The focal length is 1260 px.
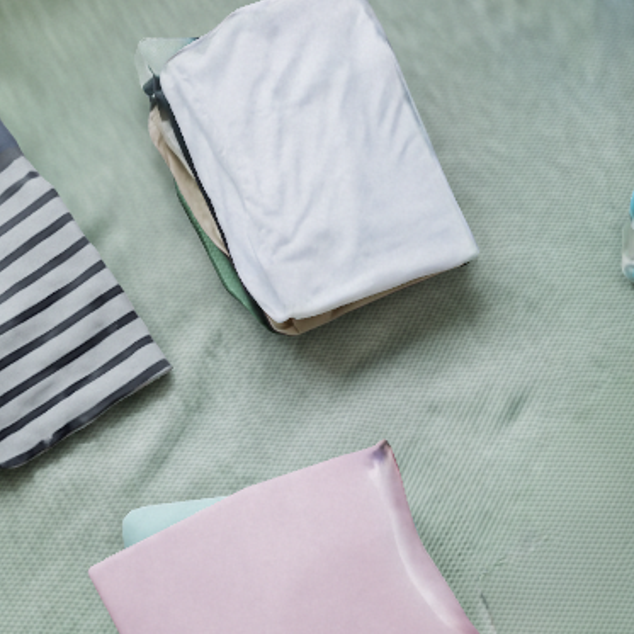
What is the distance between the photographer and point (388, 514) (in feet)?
4.005

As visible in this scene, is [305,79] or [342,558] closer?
[342,558]

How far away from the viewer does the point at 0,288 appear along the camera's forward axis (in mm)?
1360

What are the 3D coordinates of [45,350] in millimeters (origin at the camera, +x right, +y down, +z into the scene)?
(-295, 36, 1350)

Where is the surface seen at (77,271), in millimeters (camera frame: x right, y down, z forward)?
(-265, -51, 1386)

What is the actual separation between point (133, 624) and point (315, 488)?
0.222 m

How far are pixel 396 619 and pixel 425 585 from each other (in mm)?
49

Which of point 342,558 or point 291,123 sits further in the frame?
point 291,123

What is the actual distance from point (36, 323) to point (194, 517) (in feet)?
0.998

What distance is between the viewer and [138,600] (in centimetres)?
116.3

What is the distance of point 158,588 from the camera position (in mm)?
1169

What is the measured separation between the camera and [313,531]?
1201mm

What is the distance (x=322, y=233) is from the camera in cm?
137.3

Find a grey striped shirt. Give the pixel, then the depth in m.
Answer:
(38, 315), 1.359 m

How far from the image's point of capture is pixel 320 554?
1187 millimetres

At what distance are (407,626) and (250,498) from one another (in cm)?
19.3

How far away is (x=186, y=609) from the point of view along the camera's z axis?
1.163 metres
